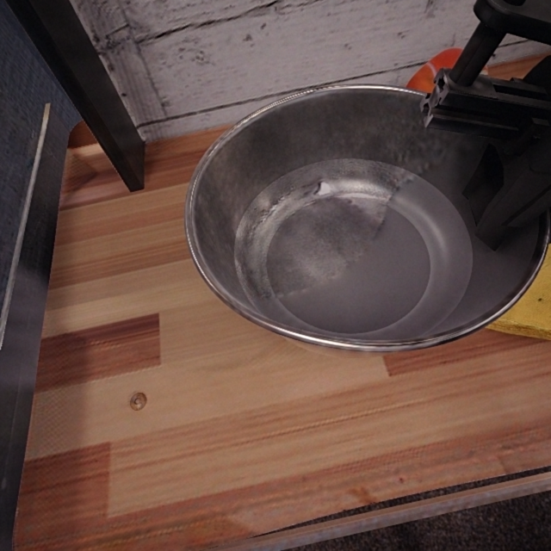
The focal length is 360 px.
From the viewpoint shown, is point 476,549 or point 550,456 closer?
point 550,456

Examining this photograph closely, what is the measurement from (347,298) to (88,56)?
187mm

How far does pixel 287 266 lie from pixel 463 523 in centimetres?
62.4

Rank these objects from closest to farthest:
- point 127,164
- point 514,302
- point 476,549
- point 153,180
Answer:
point 514,302, point 127,164, point 153,180, point 476,549

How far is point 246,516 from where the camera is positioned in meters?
0.145

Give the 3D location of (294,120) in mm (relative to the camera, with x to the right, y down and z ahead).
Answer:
(9, -69, 158)

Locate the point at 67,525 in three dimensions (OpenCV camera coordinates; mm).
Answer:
(-88, 105, 150)

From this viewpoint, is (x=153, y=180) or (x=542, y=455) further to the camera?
(x=153, y=180)

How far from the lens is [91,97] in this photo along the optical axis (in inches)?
7.37

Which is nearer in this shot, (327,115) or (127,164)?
(327,115)

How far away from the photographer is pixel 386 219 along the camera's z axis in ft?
0.562

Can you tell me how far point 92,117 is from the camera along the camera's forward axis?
0.192 metres

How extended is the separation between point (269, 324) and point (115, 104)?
0.622 feet

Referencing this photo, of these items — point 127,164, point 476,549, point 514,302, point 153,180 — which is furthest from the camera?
point 476,549

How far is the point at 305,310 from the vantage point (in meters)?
0.152

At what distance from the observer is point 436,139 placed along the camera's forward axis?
0.489 feet

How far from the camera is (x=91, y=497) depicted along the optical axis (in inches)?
6.06

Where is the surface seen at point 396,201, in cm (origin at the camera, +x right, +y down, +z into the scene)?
(5.9, -3.6, 17.4)

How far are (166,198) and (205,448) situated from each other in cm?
15.2

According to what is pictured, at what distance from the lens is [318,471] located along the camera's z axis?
149 millimetres

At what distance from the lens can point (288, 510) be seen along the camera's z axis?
144 mm

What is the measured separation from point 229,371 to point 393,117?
138 mm

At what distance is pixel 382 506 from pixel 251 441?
54.8 cm
